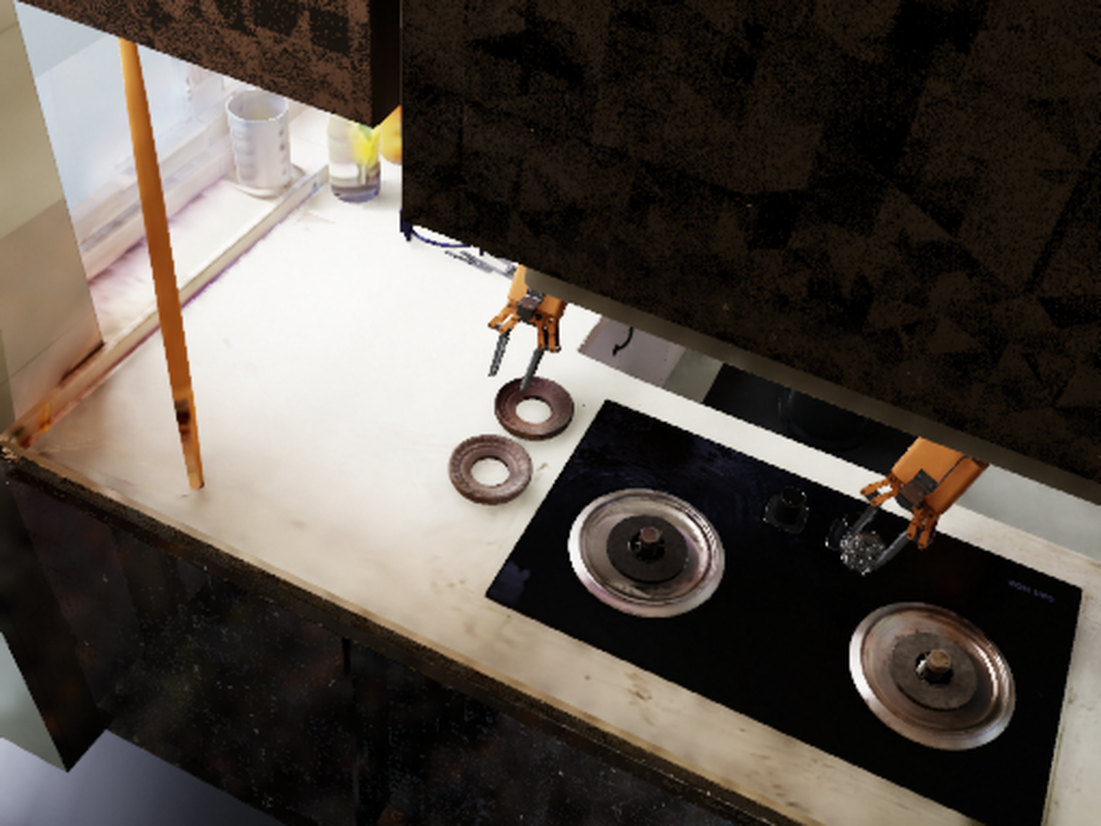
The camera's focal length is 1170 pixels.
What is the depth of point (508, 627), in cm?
151.5
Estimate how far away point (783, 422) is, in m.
2.330
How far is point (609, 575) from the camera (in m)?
1.574
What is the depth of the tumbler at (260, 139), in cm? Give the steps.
Actual size ≈ 9.5 cm
Opposite edges: (232, 142), (290, 137)
Apparent size = √((290 - 232)² + (142 - 137)²) = 58 px
Distance from the camera = focal length · actual size / apparent size = 1170 · 9.5 / 58 = 191.6 cm
